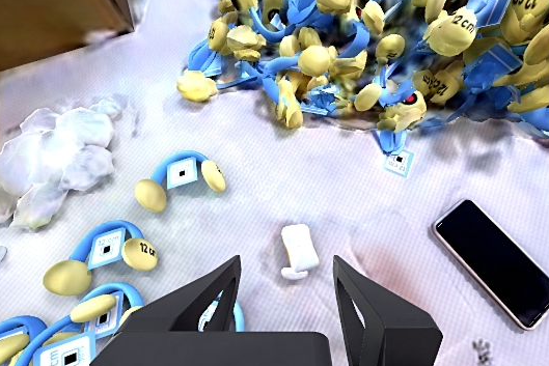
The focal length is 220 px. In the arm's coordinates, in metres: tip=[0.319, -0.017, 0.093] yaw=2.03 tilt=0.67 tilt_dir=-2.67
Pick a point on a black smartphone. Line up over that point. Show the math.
Black smartphone: pixel (537, 288)
Where the gripper would land: (290, 260)
Offset right in the picture ≈ 0.308 m
Offset up in the picture ≈ -0.033 m
Picture right, in the arm's axes = (cos(yaw), sin(yaw)) = (cos(2.03), sin(2.03)) = (-0.443, 0.896)
Picture up, in the arm's axes = (-sin(yaw), cos(yaw)) = (-0.896, -0.443)
Move = offset right * picture right + offset up * picture up = 0.308 * (-0.443, 0.896) + (-0.033) * (-0.896, -0.443) = (-0.107, 0.291) m
New position = tip + move = (0.319, -0.017) + (-0.107, 0.291) = (0.212, 0.274) m
Distance to move = sqrt((-0.107)^2 + 0.291^2) = 0.310 m
Lined up to begin with (within 0.02 m)? 0.310 >= 0.02, so no
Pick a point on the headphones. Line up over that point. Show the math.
Headphones: pixel (138, 254)
Where the gripper would land: (290, 260)
Offset right in the picture ≈ -0.179 m
Offset up in the picture ≈ 0.007 m
Picture right, in the arm's axes = (cos(yaw), sin(yaw)) = (cos(2.03), sin(2.03)) = (-0.443, 0.896)
Picture up, in the arm's axes = (-sin(yaw), cos(yaw)) = (-0.896, -0.443)
Move = offset right * picture right + offset up * picture up = -0.179 * (-0.443, 0.896) + 0.007 * (-0.896, -0.443) = (0.073, -0.163) m
New position = tip + move = (0.319, -0.017) + (0.073, -0.163) = (0.392, -0.180) m
Distance to move = sqrt(0.073^2 + (-0.163)^2) = 0.179 m
Lined up to begin with (within 0.02 m)? 0.179 >= 0.02, so no
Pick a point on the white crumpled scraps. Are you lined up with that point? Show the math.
White crumpled scraps: pixel (52, 162)
Where the gripper would land: (290, 260)
Offset right in the picture ≈ -0.332 m
Offset up in the picture ≈ 0.130 m
Picture right, in the arm's axes = (cos(yaw), sin(yaw)) = (cos(2.03), sin(2.03)) = (-0.443, 0.896)
Picture up, in the arm's axes = (-sin(yaw), cos(yaw)) = (-0.896, -0.443)
Move = offset right * picture right + offset up * picture up = -0.332 * (-0.443, 0.896) + 0.130 * (-0.896, -0.443) = (0.031, -0.355) m
New position = tip + move = (0.319, -0.017) + (0.031, -0.355) = (0.350, -0.372) m
Distance to move = sqrt(0.031^2 + (-0.355)^2) = 0.356 m
Lined up (within 0.02 m)? 0.356 >= 0.02, so no
